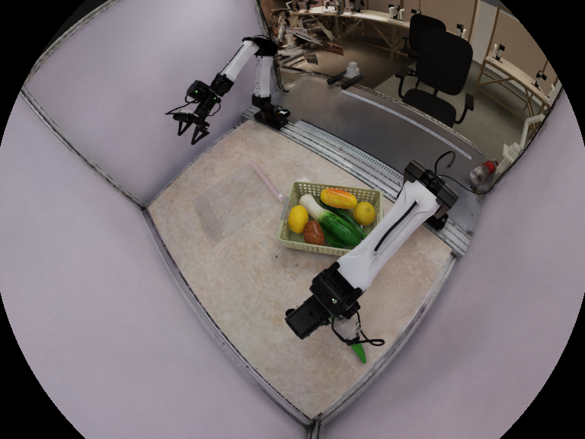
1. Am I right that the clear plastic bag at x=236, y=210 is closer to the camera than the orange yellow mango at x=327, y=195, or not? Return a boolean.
false
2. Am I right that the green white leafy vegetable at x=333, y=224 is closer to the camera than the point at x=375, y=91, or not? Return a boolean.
true
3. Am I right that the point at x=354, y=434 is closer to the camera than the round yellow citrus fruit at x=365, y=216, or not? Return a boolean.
true
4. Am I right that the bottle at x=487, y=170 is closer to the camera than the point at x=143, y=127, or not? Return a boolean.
true
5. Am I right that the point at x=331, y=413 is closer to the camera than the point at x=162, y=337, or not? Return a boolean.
false
